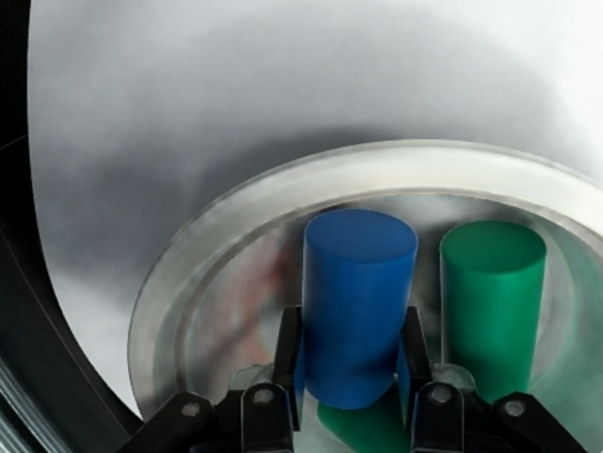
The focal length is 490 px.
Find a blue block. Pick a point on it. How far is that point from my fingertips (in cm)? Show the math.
Where the fingertips would meet: pixel (350, 327), depth ≈ 16.4 cm
Blue block: pixel (369, 245), depth ≈ 13.3 cm
Forward = object depth - fingertip depth = 13.3 - 16.4 = -3.1 cm
Right of the fingertips ≈ 0.5 cm
Down from the fingertips ≈ -2.8 cm
Straight-line distance = √(forward² + right² + down²) = √((-3.1)² + 0.5² + (-2.8)²) = 4.2 cm
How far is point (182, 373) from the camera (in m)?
0.13
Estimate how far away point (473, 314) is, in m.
0.13
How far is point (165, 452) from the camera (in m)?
0.10
